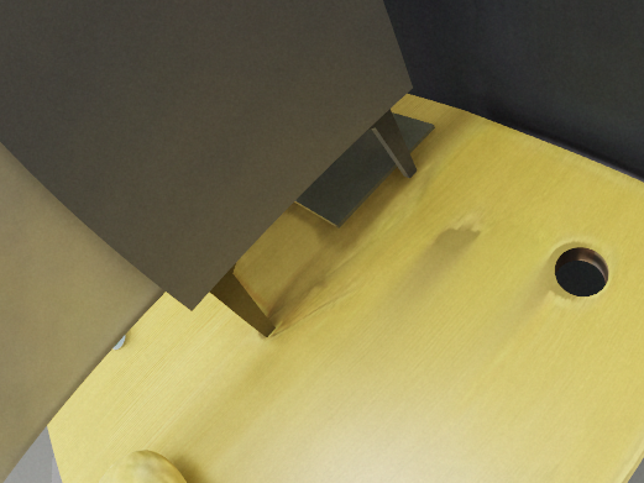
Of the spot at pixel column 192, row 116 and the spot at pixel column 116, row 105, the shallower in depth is the spot at pixel column 116, row 105.
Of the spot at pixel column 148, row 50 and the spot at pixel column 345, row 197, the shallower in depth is the spot at pixel column 148, row 50.
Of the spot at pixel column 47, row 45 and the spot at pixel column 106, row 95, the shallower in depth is the spot at pixel column 47, row 45.
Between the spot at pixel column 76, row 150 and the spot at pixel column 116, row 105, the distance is 1.6 inches.
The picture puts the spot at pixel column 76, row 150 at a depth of 9.6 inches.
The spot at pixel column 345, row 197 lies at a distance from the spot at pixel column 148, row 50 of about 12.8 inches.
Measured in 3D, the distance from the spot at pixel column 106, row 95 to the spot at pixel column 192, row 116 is 2.7 inches.
